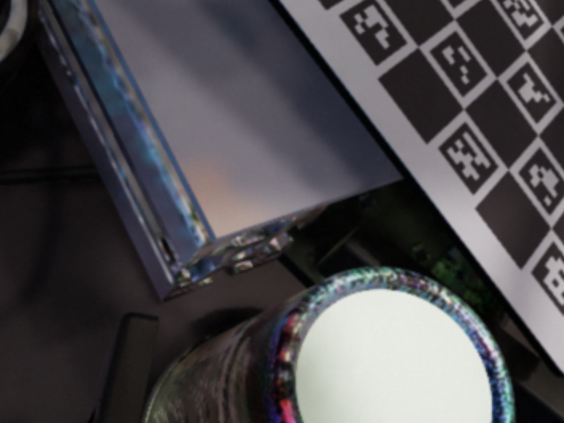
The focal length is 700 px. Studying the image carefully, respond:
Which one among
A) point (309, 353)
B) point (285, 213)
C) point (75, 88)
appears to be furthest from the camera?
point (75, 88)

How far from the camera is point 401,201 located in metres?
0.24

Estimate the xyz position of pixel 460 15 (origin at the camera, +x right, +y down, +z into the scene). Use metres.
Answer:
(0.050, -0.055, 0.198)

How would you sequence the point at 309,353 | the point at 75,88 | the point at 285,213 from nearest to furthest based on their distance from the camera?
the point at 309,353
the point at 285,213
the point at 75,88

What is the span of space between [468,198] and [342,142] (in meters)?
0.04

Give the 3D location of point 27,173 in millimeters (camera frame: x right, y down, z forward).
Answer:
(-68, -10, 195)

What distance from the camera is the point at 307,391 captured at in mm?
130

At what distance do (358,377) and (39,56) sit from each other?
142 mm

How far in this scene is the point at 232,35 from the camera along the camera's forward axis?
18.7 cm

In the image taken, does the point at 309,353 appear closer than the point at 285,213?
Yes

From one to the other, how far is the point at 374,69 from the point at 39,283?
0.334 feet

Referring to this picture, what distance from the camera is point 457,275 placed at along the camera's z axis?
0.23 meters

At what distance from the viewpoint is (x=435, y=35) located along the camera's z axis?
190 mm

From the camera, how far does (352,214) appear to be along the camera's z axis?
22.8cm

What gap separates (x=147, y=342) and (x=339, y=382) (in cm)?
3.8

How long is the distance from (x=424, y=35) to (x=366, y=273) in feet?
0.25

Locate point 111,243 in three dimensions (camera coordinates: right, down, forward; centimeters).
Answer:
(-4.7, 0.9, 19.9)

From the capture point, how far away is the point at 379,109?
6.66 inches

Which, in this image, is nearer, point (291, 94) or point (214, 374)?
point (214, 374)

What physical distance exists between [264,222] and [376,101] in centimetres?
4.0

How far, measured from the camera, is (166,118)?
0.17 m

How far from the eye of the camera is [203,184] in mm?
163

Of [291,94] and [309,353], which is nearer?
[309,353]
